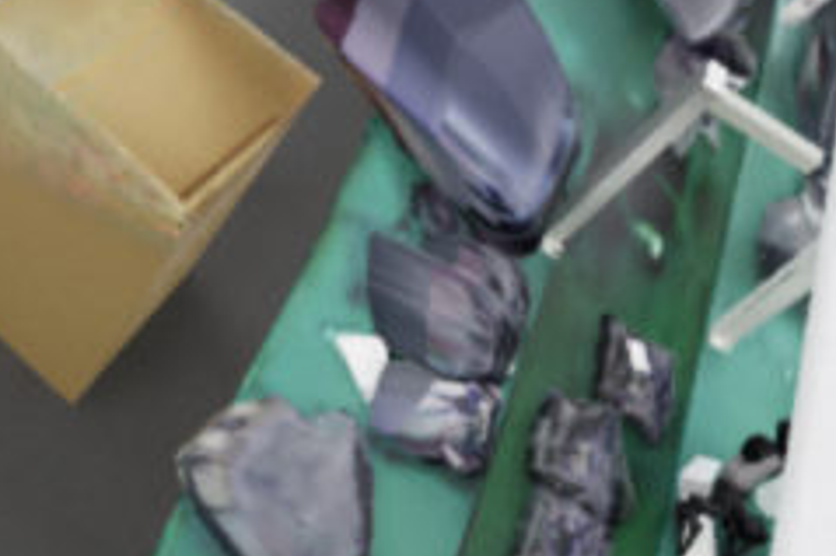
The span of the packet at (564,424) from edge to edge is 0.6 feet.
